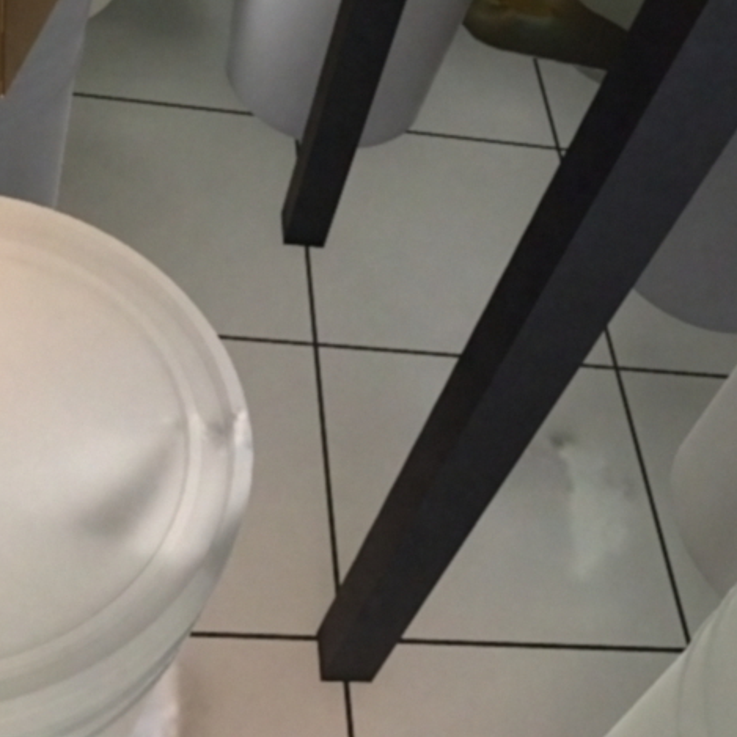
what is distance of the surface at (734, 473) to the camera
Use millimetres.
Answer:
1026
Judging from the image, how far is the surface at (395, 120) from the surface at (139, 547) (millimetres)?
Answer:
832
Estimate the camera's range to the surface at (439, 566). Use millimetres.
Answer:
795
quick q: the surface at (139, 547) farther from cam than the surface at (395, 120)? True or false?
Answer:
false
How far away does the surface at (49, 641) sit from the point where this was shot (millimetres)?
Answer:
526
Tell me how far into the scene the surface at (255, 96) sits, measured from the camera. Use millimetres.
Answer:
1294
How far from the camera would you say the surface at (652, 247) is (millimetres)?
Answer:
559
